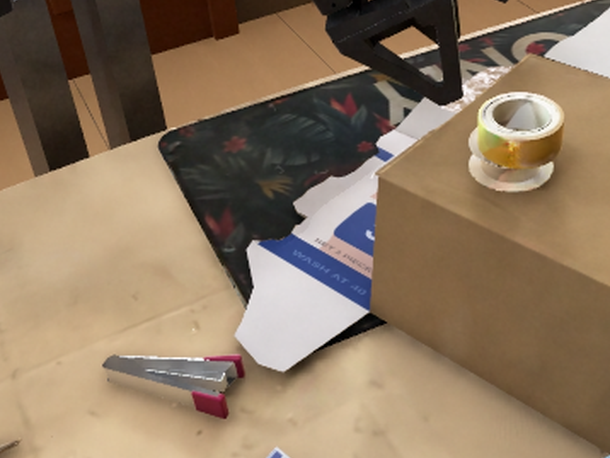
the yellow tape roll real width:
5.1 cm
